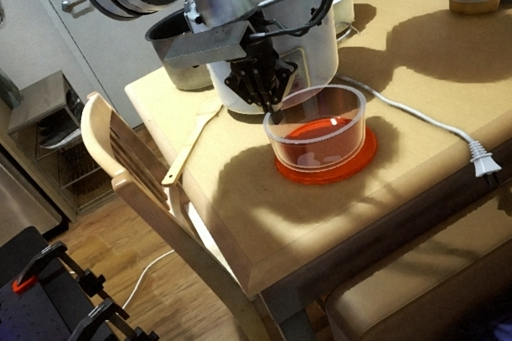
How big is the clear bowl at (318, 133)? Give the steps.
True size ~ 14.6 cm
Opposite edges: (263, 128), (365, 128)
Apparent size = 365 - 263 = 102 px
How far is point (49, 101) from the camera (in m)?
1.897
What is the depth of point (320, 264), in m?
0.503
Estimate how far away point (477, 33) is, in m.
0.666
